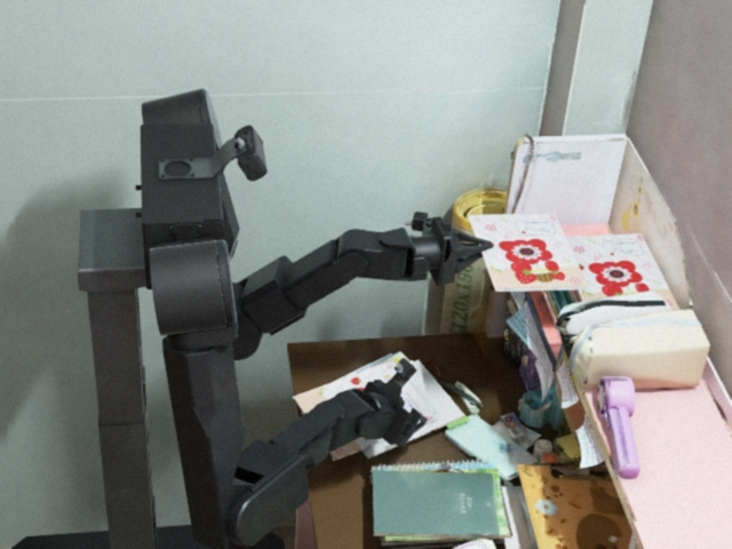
depth of the beige pencil case seen at column 610, row 350:
1.98 metres
distance from the red flower notebook seen at column 534, row 248 to the thin white notebook seen at column 426, row 382:
0.39 metres
the purple handheld fan seen at column 618, row 399 distance from the green patterned notebook seen at column 504, row 524:
0.35 metres
